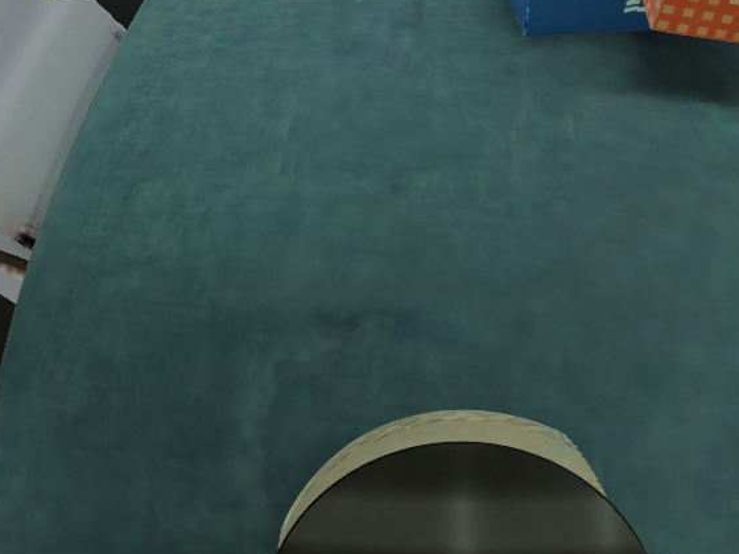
[INFO] measured depth of the point at (570, 12) (mm): 264
[INFO] the point at (648, 13) to the point at (457, 478) dist (mm): 223
[INFO] camera depth of the point at (619, 11) (mm): 262
[INFO] range to the point at (500, 503) (mm): 82
[INFO] nearest to cam (the point at (487, 536)|the point at (648, 13)): point at (487, 536)
[INFO] the point at (411, 457) depth from viewpoint (mm): 87
[INFO] est. distance the point at (487, 536) to the point at (411, 457) (mm): 17
[INFO] depth reading for the point at (457, 478) (mm): 85
